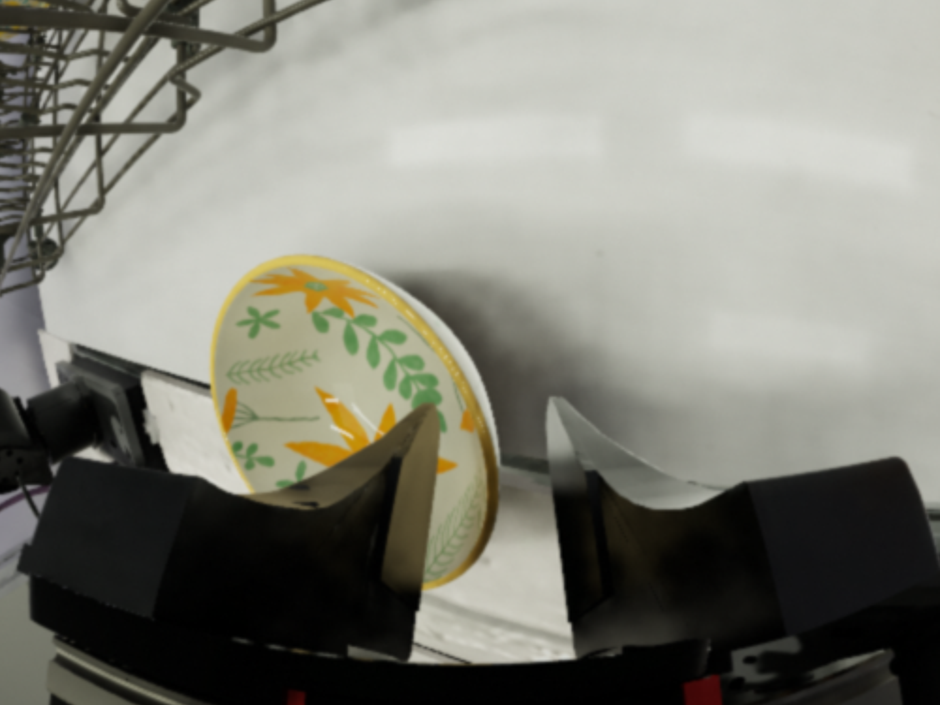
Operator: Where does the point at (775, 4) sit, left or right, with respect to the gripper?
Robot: Right.
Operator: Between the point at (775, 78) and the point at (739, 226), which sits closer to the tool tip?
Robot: The point at (739, 226).
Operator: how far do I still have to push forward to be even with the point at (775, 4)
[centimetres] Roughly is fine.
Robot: 6 cm.
